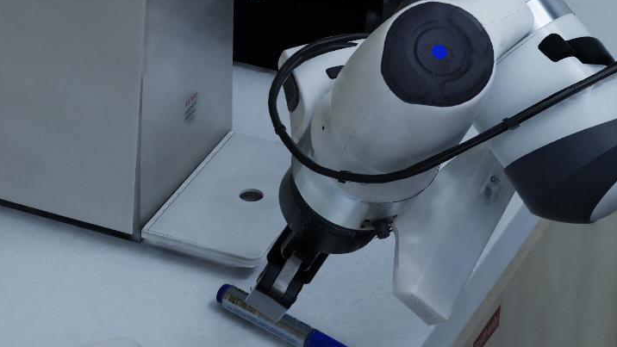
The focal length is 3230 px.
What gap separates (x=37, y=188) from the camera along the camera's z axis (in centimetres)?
252.7

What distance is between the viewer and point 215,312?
2455 mm

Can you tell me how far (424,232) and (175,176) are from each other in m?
0.48

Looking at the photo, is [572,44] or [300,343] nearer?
[572,44]

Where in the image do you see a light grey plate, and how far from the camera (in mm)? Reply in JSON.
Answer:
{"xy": [215, 213], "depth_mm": 2534}

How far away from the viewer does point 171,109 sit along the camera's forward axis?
2513 millimetres

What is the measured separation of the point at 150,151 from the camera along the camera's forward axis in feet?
8.18

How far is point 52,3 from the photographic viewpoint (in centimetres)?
244.0

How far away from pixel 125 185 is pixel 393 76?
22.34 inches

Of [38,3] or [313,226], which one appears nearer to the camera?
[313,226]

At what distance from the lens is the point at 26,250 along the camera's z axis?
2513 mm

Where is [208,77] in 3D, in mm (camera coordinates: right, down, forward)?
(-79, -77, 2576)

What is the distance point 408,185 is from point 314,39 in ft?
2.31

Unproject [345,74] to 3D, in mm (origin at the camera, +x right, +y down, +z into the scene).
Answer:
(23, -62, 2009)

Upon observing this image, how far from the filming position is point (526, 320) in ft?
9.14

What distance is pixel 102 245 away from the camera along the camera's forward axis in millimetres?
2526

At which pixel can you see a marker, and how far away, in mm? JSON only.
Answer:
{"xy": [289, 331], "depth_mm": 2414}

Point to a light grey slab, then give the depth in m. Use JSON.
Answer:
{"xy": [221, 263], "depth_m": 2.503}

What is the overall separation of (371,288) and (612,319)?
671mm

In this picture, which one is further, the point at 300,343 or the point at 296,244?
the point at 300,343
